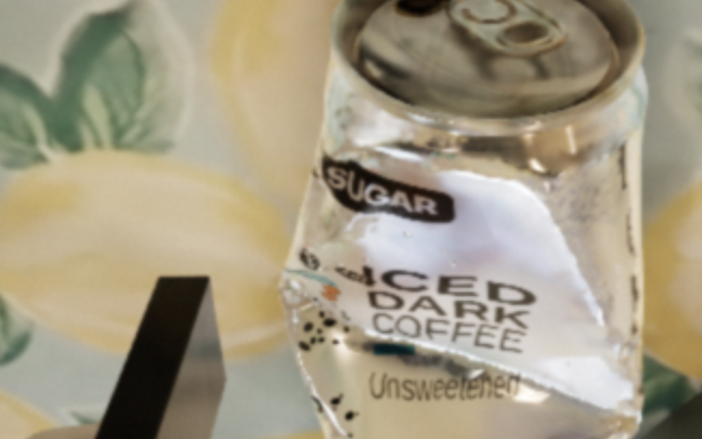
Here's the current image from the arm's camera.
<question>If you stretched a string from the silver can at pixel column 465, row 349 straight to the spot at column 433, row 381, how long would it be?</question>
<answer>11 millimetres</answer>
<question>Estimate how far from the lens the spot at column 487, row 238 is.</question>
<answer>187 millimetres</answer>
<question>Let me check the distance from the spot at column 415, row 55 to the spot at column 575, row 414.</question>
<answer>103 millimetres</answer>
